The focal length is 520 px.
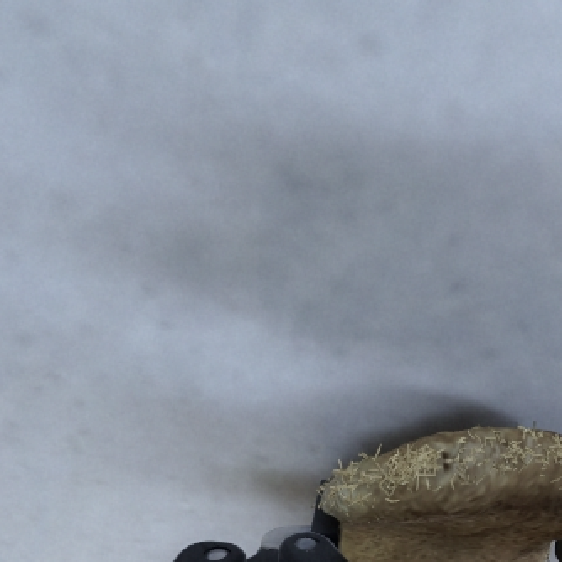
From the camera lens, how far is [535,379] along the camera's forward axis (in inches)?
4.90

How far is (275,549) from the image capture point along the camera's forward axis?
0.112 m

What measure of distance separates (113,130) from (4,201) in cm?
3.1

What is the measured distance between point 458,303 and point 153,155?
71mm

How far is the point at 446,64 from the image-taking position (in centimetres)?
9.3

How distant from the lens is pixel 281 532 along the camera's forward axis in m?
0.119

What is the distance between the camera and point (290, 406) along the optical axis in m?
0.142

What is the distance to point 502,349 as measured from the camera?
4.78 inches

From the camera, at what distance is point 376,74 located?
96 mm

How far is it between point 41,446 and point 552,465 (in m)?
0.149

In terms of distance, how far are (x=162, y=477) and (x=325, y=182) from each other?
0.113 m

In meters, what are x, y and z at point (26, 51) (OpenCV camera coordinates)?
(-0.043, -0.038, 0.104)

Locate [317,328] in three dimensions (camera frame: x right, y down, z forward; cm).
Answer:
(0.9, 1.2, 12.6)

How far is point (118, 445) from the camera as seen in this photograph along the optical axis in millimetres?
160

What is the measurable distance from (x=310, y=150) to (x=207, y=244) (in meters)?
0.031

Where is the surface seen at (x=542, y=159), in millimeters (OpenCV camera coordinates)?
(50, -23, 98)

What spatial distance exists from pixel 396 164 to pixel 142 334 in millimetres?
75

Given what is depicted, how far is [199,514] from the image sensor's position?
0.176m
